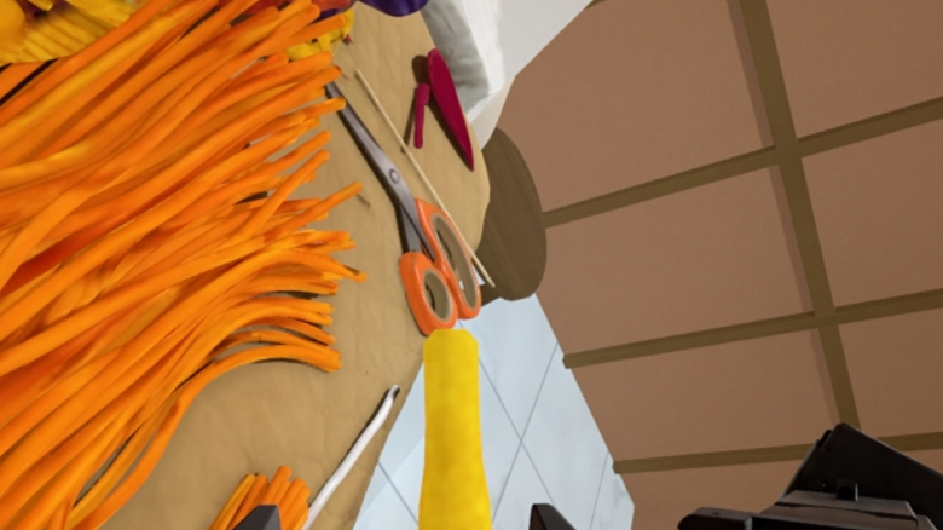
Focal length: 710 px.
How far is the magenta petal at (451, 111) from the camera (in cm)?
56.7
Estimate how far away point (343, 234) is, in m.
0.374
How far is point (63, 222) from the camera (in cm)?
23.4
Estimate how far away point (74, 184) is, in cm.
23.6
